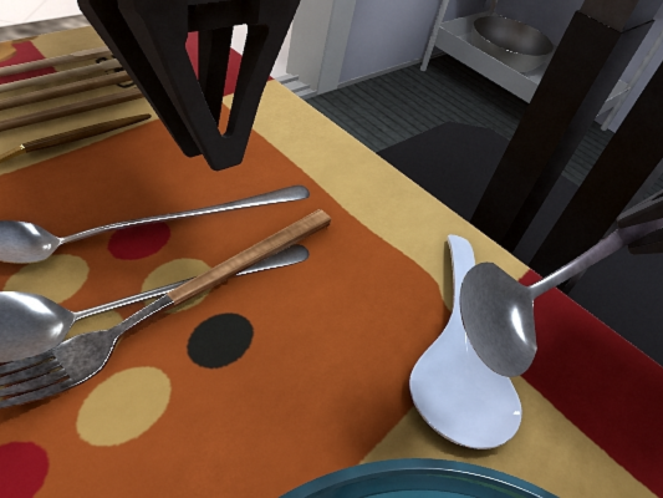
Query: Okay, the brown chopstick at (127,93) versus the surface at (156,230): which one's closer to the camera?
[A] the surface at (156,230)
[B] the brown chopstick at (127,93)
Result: [A] the surface at (156,230)
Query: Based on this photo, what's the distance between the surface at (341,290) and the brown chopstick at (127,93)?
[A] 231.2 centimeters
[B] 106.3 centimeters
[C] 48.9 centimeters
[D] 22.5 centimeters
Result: [D] 22.5 centimeters
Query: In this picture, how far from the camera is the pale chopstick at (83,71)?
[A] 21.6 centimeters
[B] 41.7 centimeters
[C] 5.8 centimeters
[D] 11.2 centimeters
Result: [B] 41.7 centimeters
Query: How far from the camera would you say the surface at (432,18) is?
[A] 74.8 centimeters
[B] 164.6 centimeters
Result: [B] 164.6 centimeters
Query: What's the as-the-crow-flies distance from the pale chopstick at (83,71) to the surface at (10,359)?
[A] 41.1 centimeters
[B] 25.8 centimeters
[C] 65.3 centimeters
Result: [B] 25.8 centimeters
